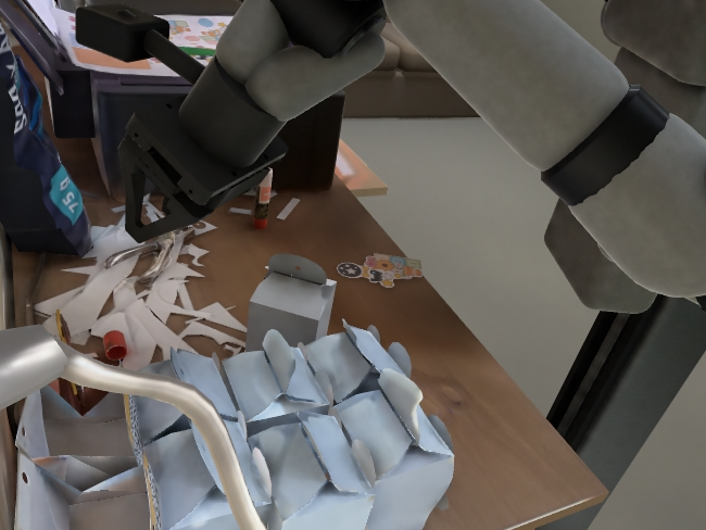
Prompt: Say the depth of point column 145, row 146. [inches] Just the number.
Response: 14.0

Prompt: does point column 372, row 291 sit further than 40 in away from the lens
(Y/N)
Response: N

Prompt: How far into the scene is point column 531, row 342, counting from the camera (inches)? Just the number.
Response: 86.2

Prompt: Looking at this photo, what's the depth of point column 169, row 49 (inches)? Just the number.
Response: 14.8

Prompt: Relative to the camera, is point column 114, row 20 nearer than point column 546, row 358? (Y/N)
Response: Y

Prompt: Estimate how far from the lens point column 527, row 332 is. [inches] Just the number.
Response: 88.0

